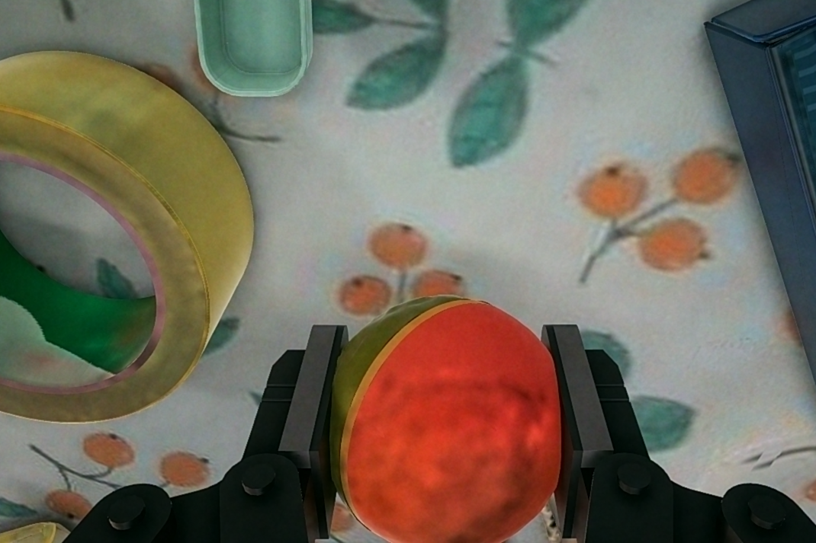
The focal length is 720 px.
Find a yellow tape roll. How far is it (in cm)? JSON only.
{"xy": [126, 157], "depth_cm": 18.0}
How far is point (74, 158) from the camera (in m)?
0.178
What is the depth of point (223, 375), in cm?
27.3
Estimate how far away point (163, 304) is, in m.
0.198
